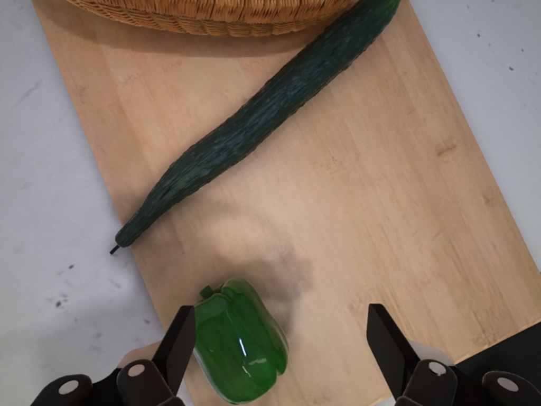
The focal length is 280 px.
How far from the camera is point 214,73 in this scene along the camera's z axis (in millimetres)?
279

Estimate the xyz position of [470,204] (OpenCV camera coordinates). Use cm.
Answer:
(20.1, 0.2, 28.1)

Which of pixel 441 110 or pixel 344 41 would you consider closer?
pixel 344 41

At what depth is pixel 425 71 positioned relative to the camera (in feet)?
0.95

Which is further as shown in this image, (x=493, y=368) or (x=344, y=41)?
(x=493, y=368)

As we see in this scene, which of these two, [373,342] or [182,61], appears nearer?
[373,342]

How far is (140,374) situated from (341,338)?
21.7 cm

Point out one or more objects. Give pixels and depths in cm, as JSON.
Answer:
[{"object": "dark green cucumber", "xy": [227, 135], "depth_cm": 23.8}, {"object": "green bell pepper", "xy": [229, 345], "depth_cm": 20.0}]

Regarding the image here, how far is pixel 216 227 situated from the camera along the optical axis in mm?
267

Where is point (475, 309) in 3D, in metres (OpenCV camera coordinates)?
(0.200, 0.104, 0.273)

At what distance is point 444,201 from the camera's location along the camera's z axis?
0.28 meters

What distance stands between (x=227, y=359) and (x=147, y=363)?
11.9cm

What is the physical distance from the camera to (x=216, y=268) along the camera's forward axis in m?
0.26

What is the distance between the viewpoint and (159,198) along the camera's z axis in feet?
0.79

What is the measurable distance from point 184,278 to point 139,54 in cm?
22.2

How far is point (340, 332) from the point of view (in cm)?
26.5

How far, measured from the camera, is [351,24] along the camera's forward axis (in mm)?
247

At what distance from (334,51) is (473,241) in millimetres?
227
